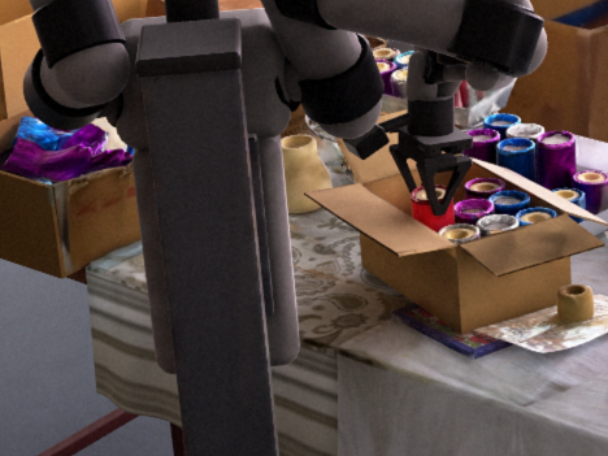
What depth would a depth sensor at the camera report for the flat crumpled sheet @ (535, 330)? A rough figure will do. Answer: roughly 267 cm
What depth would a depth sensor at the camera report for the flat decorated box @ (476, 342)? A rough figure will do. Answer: roughly 265 cm
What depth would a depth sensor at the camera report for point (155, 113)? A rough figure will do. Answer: roughly 234 cm
